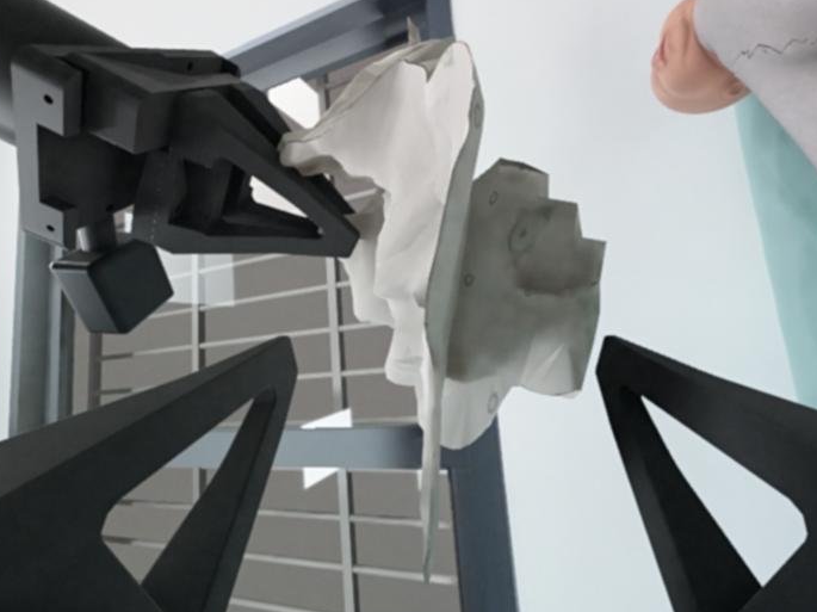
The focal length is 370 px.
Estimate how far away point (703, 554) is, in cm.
7.7
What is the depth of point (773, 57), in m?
0.243
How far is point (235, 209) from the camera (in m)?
0.183
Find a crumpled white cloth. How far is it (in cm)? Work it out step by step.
Position in the image: (453, 308)
Edge pixels: (359, 320), (597, 239)
Size in pixels = √((597 − 359)² + (320 − 239)²) = 251 px
True size ≈ 11.5 cm
Distance = focal length × true size ÷ size in pixels = 370 × 11.5 ÷ 251 = 17.0 cm
